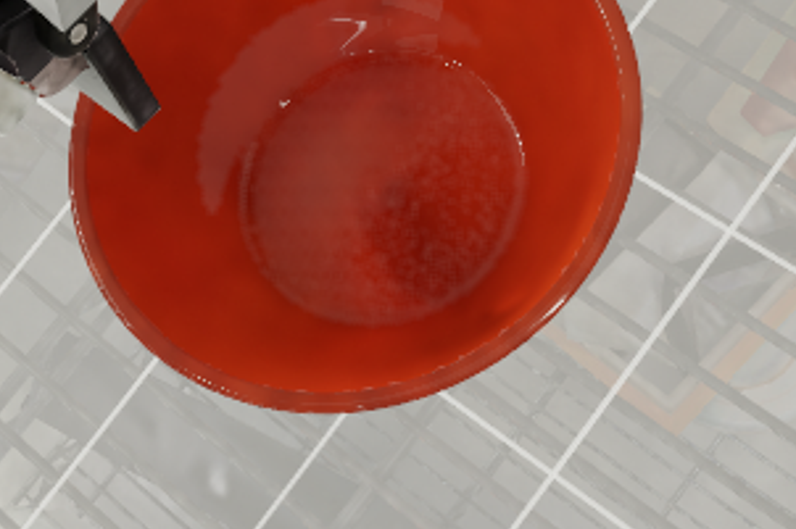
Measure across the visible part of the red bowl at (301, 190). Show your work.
True span ≈ 15.9 cm
Edge pixels: (68, 139), (640, 139)
Span in pixels = 640 - 68 = 572 px
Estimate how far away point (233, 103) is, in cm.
45.1
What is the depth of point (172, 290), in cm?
41.3
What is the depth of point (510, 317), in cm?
38.6
